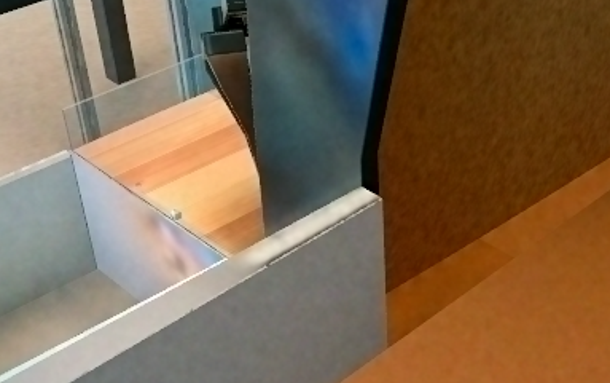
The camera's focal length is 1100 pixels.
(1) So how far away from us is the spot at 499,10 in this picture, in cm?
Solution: 54.1 cm
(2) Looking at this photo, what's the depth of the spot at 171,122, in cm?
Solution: 74.0 cm
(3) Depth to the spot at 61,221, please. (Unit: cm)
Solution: 73.0 cm
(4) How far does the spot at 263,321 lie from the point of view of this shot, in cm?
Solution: 44.6 cm
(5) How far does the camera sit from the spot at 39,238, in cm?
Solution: 72.4 cm
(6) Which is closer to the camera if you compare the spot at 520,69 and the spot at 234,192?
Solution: the spot at 520,69
